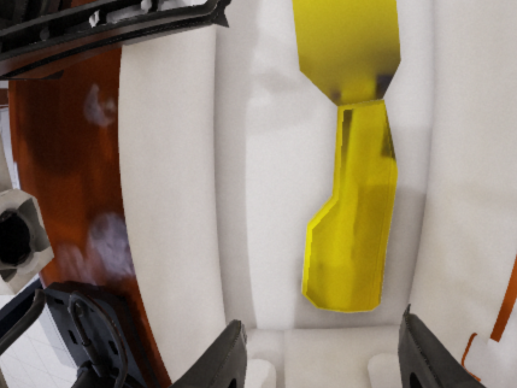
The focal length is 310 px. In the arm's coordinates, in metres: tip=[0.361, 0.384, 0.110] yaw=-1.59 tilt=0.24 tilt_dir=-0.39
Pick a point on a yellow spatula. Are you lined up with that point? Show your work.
Yellow spatula: at (341, 30)
Where the gripper would land: (311, 243)
Gap right in the picture ~ 0.019 m
Gap up in the picture ~ 0.109 m
Picture right, in the arm's axes = (cos(yaw), sin(yaw)) = (cos(-1.59), sin(-1.59)) = (-0.019, -1.000)
Picture up, in the arm's axes = (-sin(yaw), cos(yaw)) = (1.000, -0.019)
Move = gap right * picture right + gap up * picture up = 0.019 * (-0.019, -1.000) + 0.109 * (1.000, -0.019) = (0.109, -0.021) m
Target = tip + move = (0.361, 0.384) + (0.109, -0.021) = (0.470, 0.363) m
Distance to move = sqrt(0.109**2 + (-0.021)**2) = 0.111 m
Lined up (within 0.02 m)? 0.111 >= 0.02, so no
